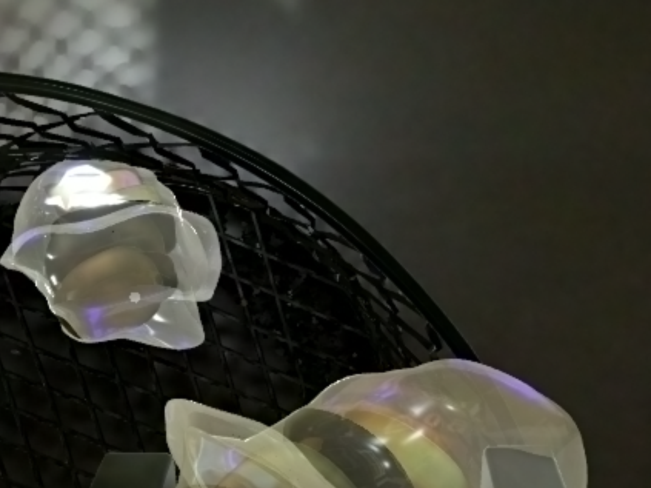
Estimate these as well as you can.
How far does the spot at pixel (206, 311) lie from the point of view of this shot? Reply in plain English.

27.2 centimeters from the camera.

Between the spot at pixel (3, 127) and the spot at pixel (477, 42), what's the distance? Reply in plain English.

Estimated: 11.0 centimeters.

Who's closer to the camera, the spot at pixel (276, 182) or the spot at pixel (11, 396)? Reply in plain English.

Should be the spot at pixel (276, 182).

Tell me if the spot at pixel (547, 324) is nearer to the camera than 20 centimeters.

no

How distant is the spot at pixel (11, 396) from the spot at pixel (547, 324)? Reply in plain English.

Approximately 12.9 centimeters.

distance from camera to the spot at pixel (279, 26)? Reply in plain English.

Approximately 26.0 centimeters.

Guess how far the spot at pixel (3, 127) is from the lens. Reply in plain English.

Its depth is about 26.6 centimeters.

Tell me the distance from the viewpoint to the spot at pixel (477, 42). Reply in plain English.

26.1 centimeters or so.

